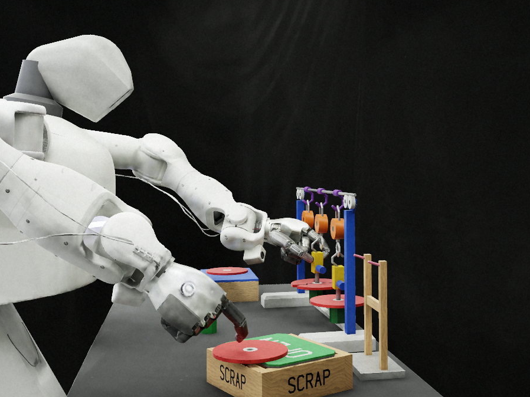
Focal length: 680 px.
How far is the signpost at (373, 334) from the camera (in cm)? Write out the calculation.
Real size ≈ 23.1 cm
Opposite edges: (364, 254), (379, 379)
Apparent size = √((379 − 364)² + (379 − 254)²) = 126 px
Distance = focal length × real size ÷ apparent size = 680 × 23.1 ÷ 126 = 124.7 cm
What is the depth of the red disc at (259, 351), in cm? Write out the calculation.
Real size ≈ 12.2 cm
Opposite edges: (212, 351), (288, 351)
Apparent size = 288 − 212 = 76 px
Distance = focal length × real size ÷ apparent size = 680 × 12.2 ÷ 76 = 109.2 cm
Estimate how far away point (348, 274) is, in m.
1.364
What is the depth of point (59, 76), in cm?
141.1
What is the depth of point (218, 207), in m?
1.651
